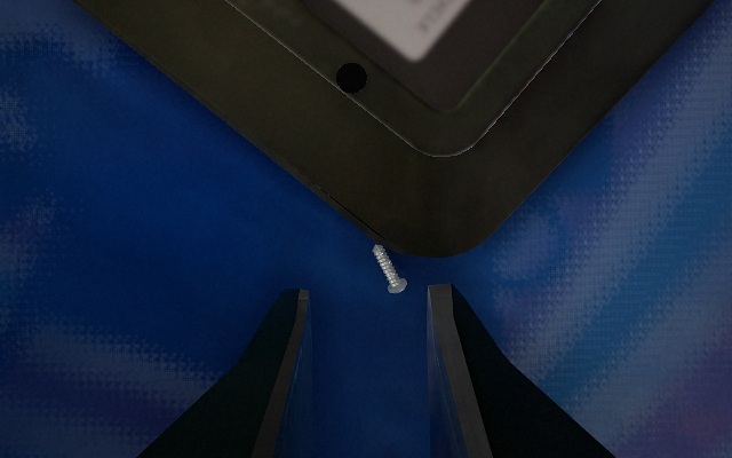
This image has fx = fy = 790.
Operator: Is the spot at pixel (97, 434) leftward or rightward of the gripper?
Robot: Left
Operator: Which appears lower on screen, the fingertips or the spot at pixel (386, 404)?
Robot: The spot at pixel (386, 404)
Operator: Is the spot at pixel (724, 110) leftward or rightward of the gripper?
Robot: Right
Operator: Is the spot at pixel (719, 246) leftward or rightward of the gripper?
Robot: Right
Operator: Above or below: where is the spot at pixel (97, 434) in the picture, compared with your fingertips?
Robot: Below
